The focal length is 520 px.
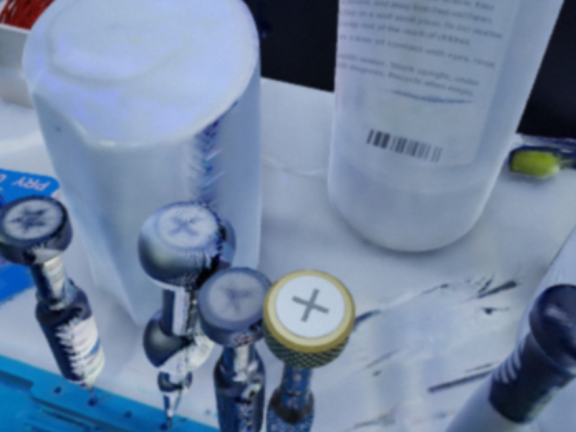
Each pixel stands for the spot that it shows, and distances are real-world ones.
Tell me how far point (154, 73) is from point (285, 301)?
0.091 metres

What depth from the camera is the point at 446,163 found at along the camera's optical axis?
20.4 centimetres

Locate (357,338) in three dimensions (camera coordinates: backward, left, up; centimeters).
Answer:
(-23.0, -3.1, -5.4)

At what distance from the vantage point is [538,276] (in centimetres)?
24.7

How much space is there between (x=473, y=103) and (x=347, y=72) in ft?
0.168

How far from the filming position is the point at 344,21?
194 millimetres

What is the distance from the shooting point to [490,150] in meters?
0.205

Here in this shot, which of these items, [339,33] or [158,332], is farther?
[339,33]

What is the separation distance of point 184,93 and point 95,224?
0.062 meters

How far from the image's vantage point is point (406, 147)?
20.2cm

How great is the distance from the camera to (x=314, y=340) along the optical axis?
3.58 inches

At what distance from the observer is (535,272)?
0.248 m

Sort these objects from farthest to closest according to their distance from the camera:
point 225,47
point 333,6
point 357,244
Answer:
point 333,6 → point 357,244 → point 225,47

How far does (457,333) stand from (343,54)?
13.2 cm

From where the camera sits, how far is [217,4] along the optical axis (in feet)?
0.574

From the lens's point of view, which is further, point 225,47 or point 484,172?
point 484,172

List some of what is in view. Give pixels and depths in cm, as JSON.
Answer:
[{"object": "screwdriver", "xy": [316, 312], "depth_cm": 9.4}, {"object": "translucent white bottle", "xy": [423, 82], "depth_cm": 18.1}]

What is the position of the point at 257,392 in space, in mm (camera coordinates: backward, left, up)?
(-138, 8, -46)
